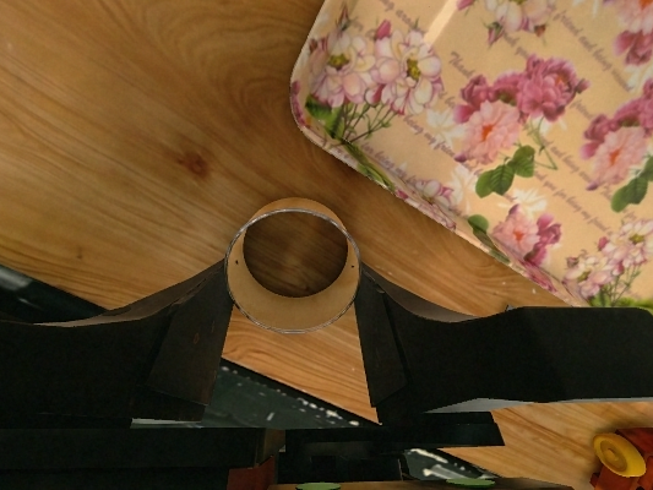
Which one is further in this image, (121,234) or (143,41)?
(121,234)

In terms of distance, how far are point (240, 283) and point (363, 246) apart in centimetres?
7.9

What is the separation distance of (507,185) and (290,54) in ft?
0.468

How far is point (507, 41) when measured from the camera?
12.9cm

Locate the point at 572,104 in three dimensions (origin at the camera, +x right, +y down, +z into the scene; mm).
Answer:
(134, -76, 142)

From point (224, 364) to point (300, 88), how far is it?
0.188 meters

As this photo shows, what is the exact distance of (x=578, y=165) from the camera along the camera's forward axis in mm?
154

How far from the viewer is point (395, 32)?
0.123 m

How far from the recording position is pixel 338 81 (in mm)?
127

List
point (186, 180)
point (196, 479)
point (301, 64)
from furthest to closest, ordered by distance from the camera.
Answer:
1. point (186, 180)
2. point (301, 64)
3. point (196, 479)

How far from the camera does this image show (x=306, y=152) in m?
0.141

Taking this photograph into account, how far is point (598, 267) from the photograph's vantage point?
0.588 feet

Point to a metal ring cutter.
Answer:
[346,287]

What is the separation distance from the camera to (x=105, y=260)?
0.150 metres

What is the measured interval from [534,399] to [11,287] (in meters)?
0.254

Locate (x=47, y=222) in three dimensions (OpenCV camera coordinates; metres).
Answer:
(-0.165, -0.013, 0.139)

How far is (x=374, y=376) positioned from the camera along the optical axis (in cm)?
10.9

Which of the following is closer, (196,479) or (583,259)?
(196,479)
